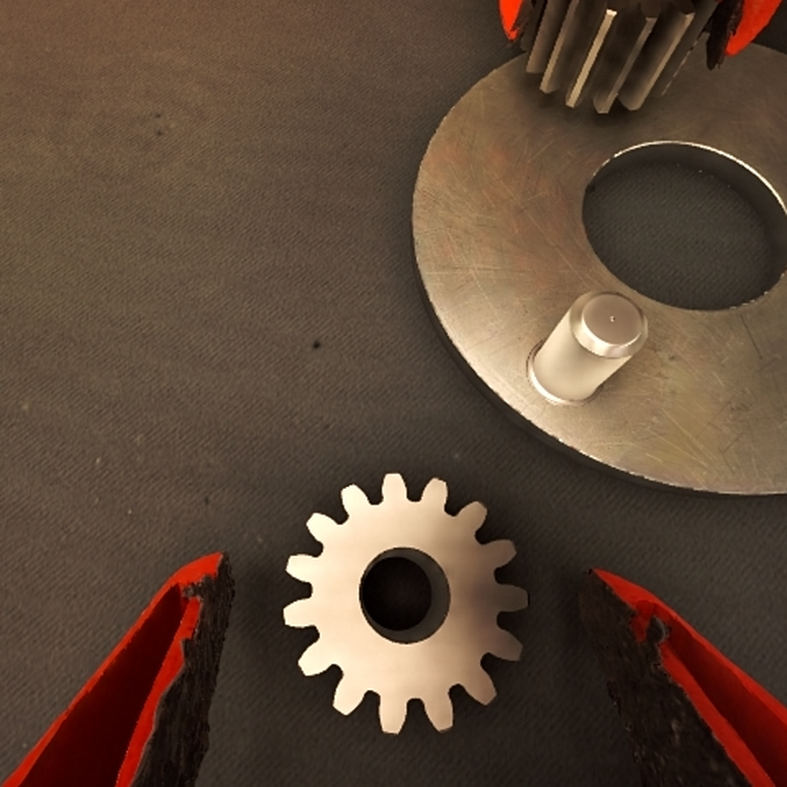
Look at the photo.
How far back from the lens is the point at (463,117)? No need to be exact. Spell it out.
Fifteen centimetres.

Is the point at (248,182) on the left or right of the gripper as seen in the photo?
Left.

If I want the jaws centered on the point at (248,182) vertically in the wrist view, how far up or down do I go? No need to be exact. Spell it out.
Up by eight centimetres.

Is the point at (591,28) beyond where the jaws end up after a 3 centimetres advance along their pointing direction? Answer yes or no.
Yes.

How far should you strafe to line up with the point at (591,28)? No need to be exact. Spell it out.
Right by four centimetres.

